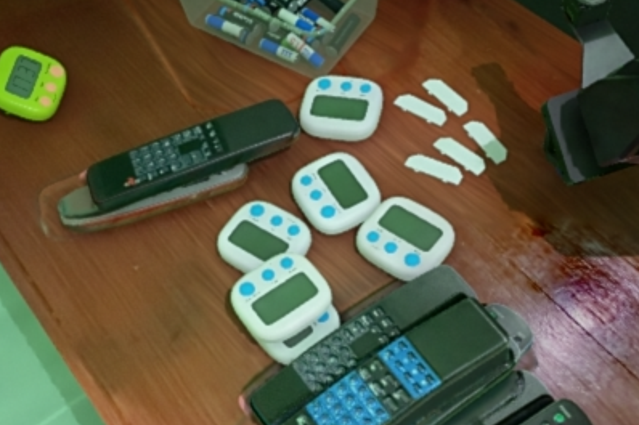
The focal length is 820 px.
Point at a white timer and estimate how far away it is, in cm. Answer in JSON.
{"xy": [281, 289], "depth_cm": 66.8}
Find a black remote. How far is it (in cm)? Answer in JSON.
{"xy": [455, 353], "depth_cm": 59.4}
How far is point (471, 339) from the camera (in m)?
0.597
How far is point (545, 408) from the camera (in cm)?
61.4
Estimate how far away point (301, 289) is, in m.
0.665
